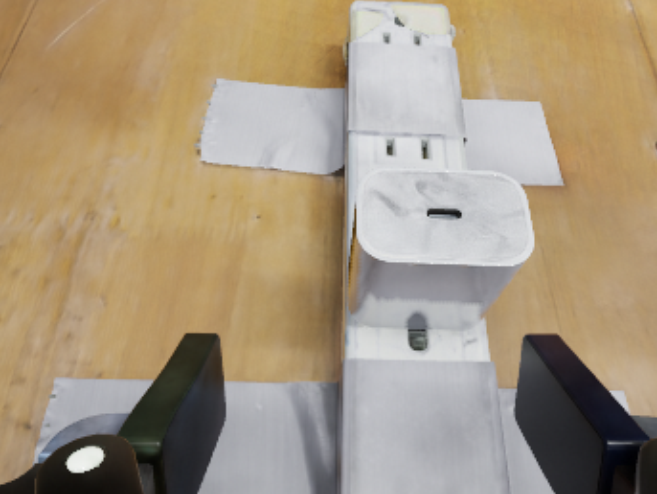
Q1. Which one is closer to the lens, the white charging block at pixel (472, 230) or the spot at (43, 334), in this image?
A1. the white charging block at pixel (472, 230)

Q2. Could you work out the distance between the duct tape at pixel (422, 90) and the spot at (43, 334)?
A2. 16.1 centimeters

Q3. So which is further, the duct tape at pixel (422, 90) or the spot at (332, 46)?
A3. the spot at (332, 46)

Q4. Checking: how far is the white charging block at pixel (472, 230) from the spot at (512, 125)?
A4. 12.9 centimeters

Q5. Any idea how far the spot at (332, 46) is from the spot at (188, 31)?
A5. 7.0 centimeters

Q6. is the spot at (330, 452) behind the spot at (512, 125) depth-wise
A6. no

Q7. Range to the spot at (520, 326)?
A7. 18.4 centimeters

